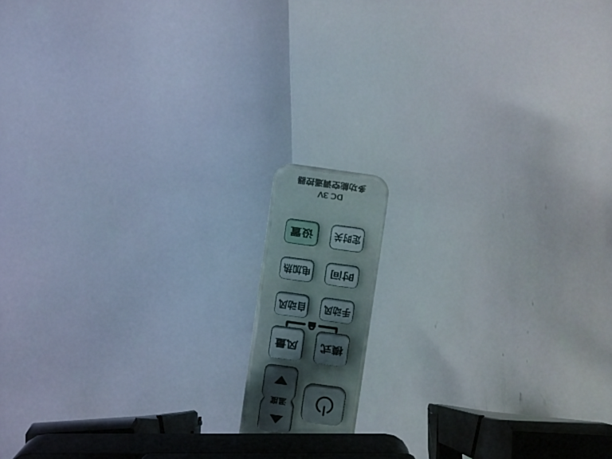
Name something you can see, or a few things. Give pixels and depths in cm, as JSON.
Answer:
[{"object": "white remote control", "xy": [297, 340], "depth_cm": 21.0}]

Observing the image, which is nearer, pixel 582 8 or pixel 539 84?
pixel 582 8

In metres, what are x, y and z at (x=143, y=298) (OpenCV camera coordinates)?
(-0.166, 0.070, 0.711)

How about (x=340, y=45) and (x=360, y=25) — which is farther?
(x=340, y=45)

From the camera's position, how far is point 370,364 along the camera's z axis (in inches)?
21.23

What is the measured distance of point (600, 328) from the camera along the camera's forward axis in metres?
0.280

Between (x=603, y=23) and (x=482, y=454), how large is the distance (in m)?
0.179

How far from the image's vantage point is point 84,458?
11.8cm

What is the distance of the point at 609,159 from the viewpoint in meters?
0.262

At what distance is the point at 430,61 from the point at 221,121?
0.325 metres

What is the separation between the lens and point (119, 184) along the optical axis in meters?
0.662

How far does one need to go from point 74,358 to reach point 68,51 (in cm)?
30.6

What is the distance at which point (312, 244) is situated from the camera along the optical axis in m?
0.209

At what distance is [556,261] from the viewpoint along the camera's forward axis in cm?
30.1

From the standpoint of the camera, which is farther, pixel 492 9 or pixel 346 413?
pixel 492 9

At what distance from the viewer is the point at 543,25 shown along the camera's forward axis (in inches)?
11.32

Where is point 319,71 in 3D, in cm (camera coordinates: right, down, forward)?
(1.1, -12.8, 56.1)

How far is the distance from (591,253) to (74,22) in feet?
1.600
